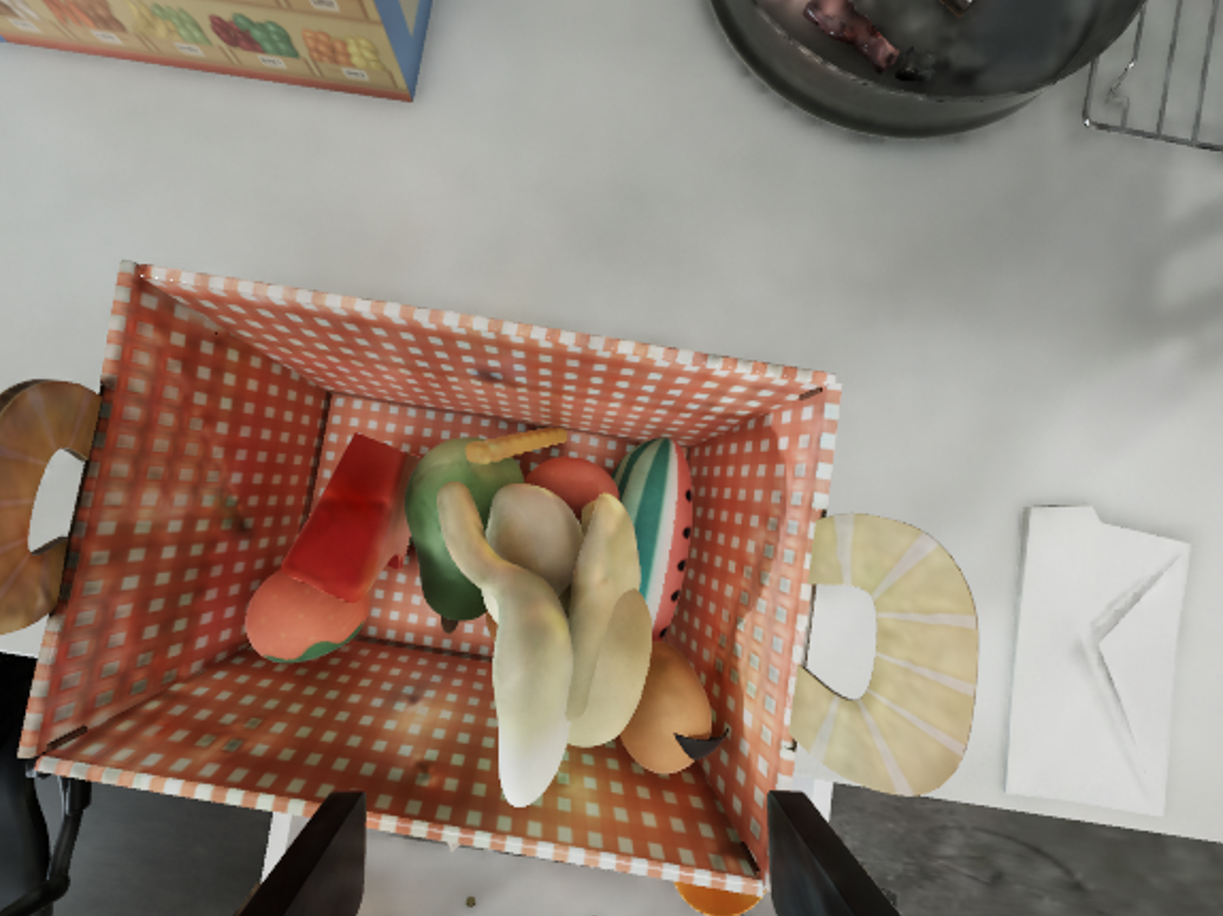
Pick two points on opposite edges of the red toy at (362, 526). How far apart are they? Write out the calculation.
Actual span ≈ 6.5 cm
Endpoints: (326, 593), (405, 451)
Apparent span = √((405 − 326)² + (593 − 451)²) = 162 px
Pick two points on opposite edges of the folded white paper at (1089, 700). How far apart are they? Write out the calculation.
Actual span ≈ 15.7 cm
Endpoints: (1079, 802), (1107, 524)
Apparent span = √((1107 − 1079)² + (802 − 524)²) = 279 px
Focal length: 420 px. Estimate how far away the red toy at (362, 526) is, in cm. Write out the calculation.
Distance = focal length × actual span / apparent span = 420 × 6.5 / 162 = 16.9 cm
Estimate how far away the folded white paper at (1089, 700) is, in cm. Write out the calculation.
Distance = focal length × actual span / apparent span = 420 × 15.7 / 279 = 23.6 cm
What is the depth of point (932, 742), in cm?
11.5
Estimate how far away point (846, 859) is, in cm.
6.5
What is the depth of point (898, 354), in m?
0.252
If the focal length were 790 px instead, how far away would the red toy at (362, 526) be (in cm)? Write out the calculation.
Distance = focal length × actual span / apparent span = 790 × 6.5 / 162 = 31.7 cm
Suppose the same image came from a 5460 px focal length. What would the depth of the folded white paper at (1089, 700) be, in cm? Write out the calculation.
Distance = focal length × actual span / apparent span = 5460 × 15.7 / 279 = 307.2 cm
